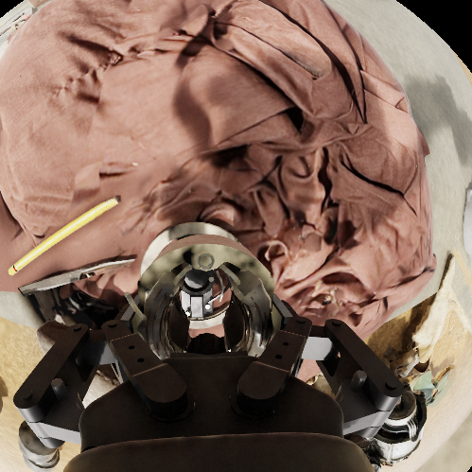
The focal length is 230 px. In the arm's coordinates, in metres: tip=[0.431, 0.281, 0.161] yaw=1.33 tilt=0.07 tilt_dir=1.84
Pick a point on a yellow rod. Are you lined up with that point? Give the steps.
Yellow rod: at (66, 229)
Going straight down, the gripper lands at: (199, 275)
Offset right in the image: about -0.135 m
Offset up in the image: about 0.053 m
Image right, in the arm's axes = (cos(yaw), sin(yaw)) = (cos(1.33), sin(1.33)) = (0.238, 0.971)
Image up, in the arm's axes = (-sin(yaw), cos(yaw)) = (-0.971, 0.238)
Move = offset right * image right + offset up * image up = -0.135 * (0.238, 0.971) + 0.053 * (-0.971, 0.238) = (-0.084, -0.118) m
Goal = tip + move = (0.431, 0.281) + (-0.084, -0.118) = (0.347, 0.163) m
Distance to move = sqrt((-0.084)^2 + (-0.118)^2) = 0.145 m
Lined up (within 0.02 m)? 0.145 >= 0.02, so no
